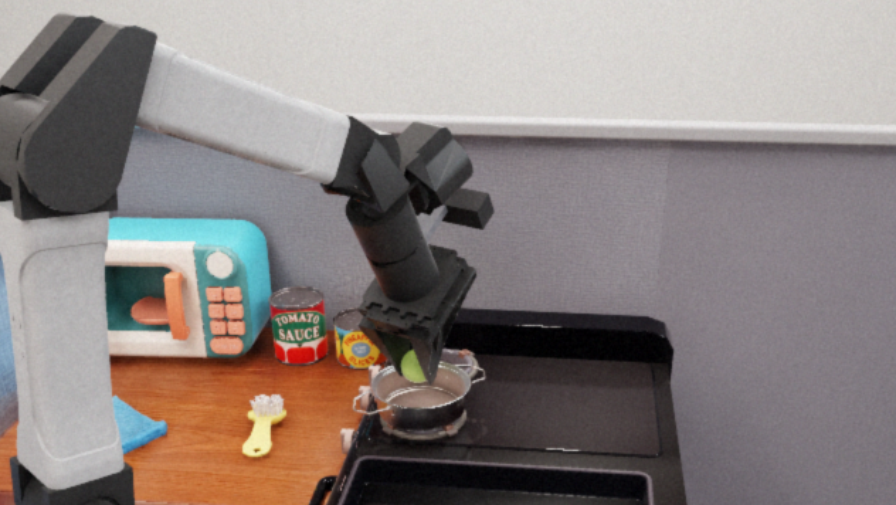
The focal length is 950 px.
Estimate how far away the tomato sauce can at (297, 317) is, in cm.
123.9
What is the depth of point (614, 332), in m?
1.07
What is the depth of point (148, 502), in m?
0.94
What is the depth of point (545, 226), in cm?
117.9
